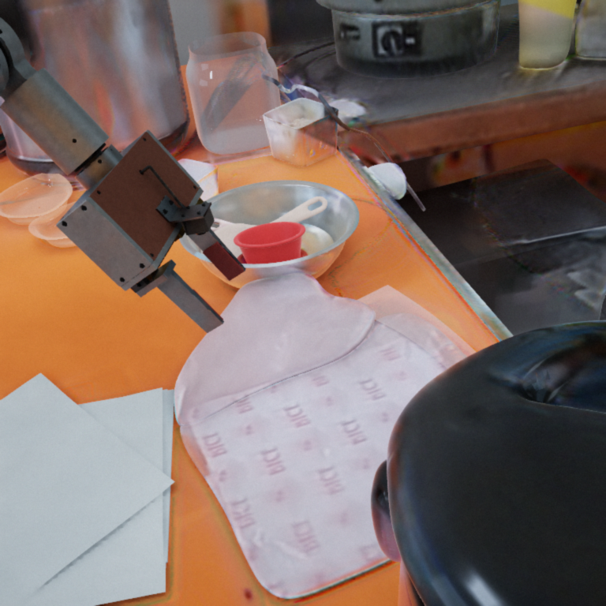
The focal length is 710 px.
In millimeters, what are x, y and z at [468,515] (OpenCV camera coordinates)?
(74, 95, 317)

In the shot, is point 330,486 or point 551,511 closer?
point 551,511

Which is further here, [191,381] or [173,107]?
[173,107]

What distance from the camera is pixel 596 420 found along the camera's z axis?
34.2 cm

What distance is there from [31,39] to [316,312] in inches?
27.74

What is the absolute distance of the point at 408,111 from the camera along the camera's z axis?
1422mm

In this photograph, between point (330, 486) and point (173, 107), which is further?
point (173, 107)

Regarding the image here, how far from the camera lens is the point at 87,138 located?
2.051ft

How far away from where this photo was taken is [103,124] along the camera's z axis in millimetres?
1241

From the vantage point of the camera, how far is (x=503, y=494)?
1.047 ft

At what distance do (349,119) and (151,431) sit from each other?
88.7 centimetres

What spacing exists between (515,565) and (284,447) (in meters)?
0.412

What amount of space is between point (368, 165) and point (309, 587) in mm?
1005

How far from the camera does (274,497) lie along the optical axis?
640mm

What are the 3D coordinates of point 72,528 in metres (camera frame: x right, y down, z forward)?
(-0.205, 0.200, 0.632)

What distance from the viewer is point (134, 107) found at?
1.253 meters

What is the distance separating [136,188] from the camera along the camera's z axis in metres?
0.649
